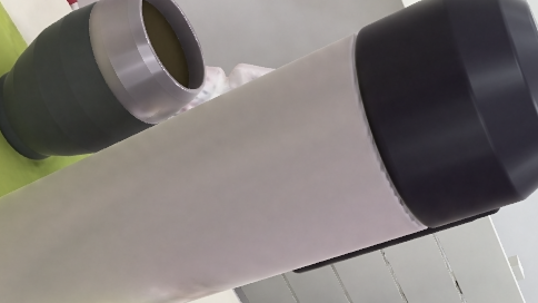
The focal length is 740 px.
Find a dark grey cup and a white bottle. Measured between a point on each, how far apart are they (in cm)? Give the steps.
Dark grey cup: at (79, 94), depth ≈ 39.2 cm
White bottle: at (101, 214), depth ≈ 30.7 cm
Offset across the image ≈ 6.5 cm
Depth offset = 39.2 − 30.7 = 8.5 cm
Straight-line distance = √(offset across the image² + depth offset²) = √(6.5² + 8.5²) = 10.7 cm
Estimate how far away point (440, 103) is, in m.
0.236
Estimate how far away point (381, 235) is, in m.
0.271
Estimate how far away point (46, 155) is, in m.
0.452
